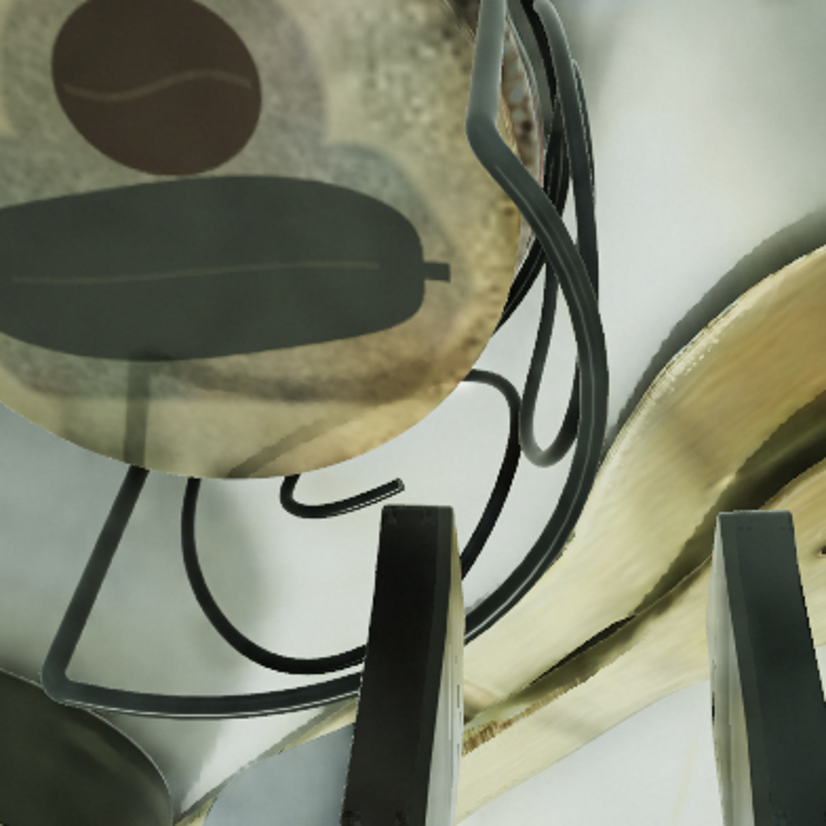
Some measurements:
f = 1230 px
How far do the fingertips need to slide left or right to match up with pixel (x=161, y=5)?
(A) left by 57 millimeters (B) right by 57 millimeters
Answer: A
Relative to my gripper, is pixel (x=433, y=64) on the left or the right?
(A) left (B) right
Answer: A
Are you pointing at the wire holder @ (x=574, y=266) closely enough that the miss is under 40 millimeters?
(A) Yes (B) No
Answer: A
How far forward of the tool tip is the wire holder @ (x=574, y=266), along the tool axis?
(A) 13 millimeters (B) 28 millimeters
Answer: B
In this picture, pixel (x=201, y=433) is left of the gripper or right?
(A) left (B) right
Answer: A
How far in the gripper's pointing direction does pixel (x=201, y=433) lie beyond the fingertips?
(A) 38 millimeters (B) 60 millimeters (C) 95 millimeters
Answer: B
